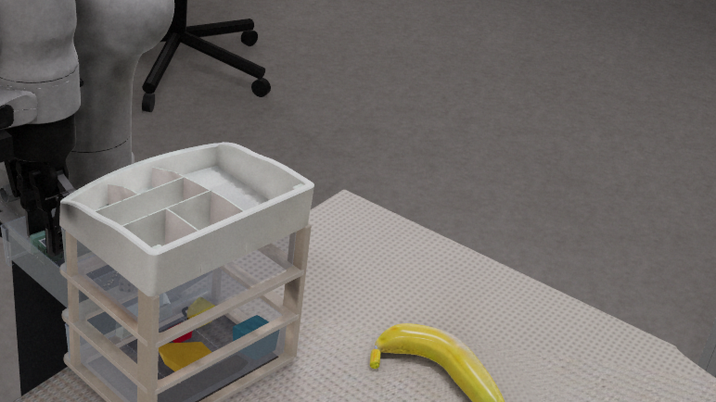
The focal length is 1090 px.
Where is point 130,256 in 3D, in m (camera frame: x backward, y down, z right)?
(-1.015, 0.052, -0.214)

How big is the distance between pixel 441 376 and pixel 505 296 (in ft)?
0.625

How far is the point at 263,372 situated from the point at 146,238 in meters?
0.243

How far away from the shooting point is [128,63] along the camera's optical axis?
122.3 cm

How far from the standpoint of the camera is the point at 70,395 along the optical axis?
1156 mm

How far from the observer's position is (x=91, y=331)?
3.751 feet

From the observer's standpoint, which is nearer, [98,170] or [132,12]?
[132,12]

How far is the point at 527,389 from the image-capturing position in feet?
4.111

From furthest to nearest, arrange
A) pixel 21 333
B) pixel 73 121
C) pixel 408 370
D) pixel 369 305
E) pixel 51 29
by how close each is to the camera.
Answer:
pixel 21 333
pixel 369 305
pixel 408 370
pixel 73 121
pixel 51 29

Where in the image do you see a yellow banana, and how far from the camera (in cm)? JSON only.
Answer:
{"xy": [405, 341], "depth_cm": 126.0}

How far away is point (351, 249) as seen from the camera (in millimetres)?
1447

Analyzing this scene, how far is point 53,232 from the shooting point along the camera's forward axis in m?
1.168

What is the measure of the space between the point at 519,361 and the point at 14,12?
0.692 m

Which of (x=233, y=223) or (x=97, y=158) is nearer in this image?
(x=233, y=223)

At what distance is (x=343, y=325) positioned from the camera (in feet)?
4.299

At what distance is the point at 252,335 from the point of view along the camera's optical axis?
1.168 metres

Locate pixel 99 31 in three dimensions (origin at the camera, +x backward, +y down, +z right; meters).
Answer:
(-1.150, -0.179, -0.274)

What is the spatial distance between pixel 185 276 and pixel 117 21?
293mm
